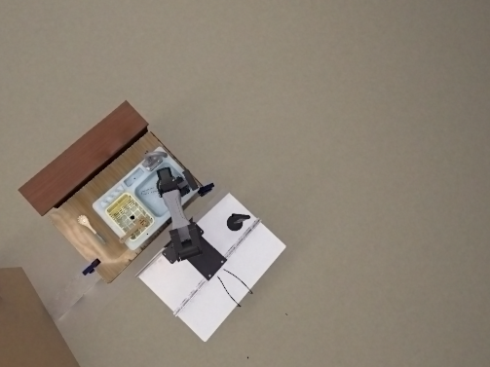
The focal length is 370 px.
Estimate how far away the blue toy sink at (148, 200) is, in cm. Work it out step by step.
Physical size ~ 26.8 cm
Endpoints: (124, 176), (167, 220)
Size in pixels = sqrt((167 - 124)**2 + (220 - 176)**2) = 62 px
Distance = focal length * physical size / size in pixels = 370 * 26.8 / 62 = 159.9 cm
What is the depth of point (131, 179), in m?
1.673
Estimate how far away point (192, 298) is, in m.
1.617
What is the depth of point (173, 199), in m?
1.360
